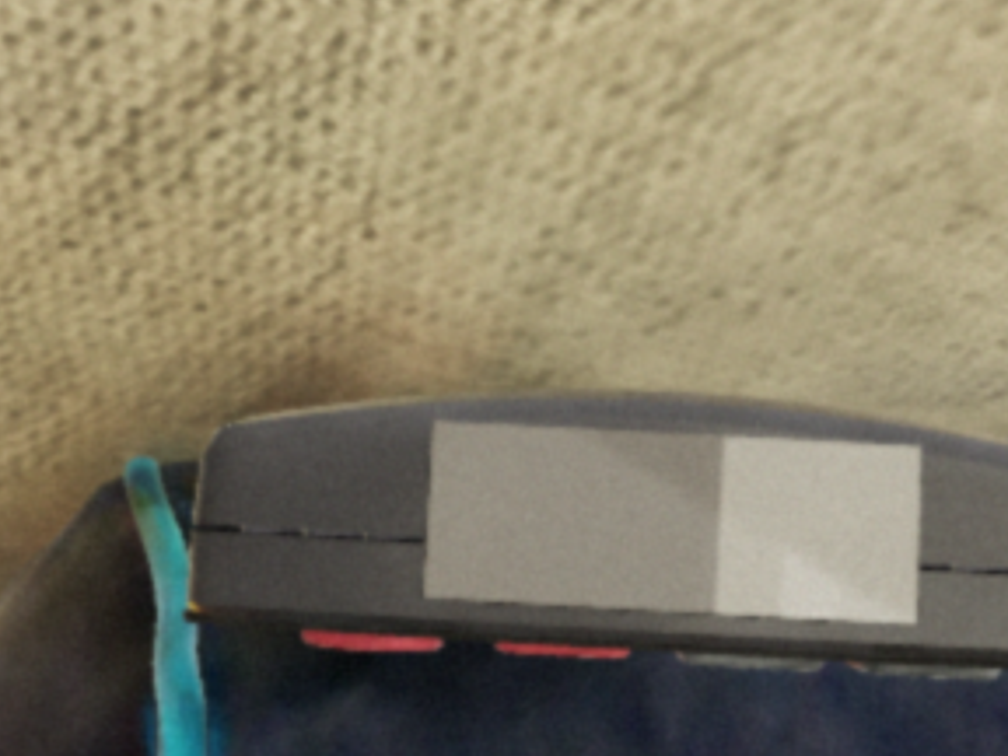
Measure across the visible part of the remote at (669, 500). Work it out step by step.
Physical size ≈ 1.3 cm
Edge pixels: (662, 650), (675, 392)
Apparent size = √((675 - 662)² + (650 - 392)²) = 258 px
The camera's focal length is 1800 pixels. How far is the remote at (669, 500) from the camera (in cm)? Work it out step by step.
Depth = focal length × physical size / apparent size = 1800 × 1.3 / 258 = 9.1 cm
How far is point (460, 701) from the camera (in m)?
0.181
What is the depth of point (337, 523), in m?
0.089
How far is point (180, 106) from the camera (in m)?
0.173
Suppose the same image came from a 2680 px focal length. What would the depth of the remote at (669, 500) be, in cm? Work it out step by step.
Depth = focal length × physical size / apparent size = 2680 × 1.3 / 258 = 13.5 cm
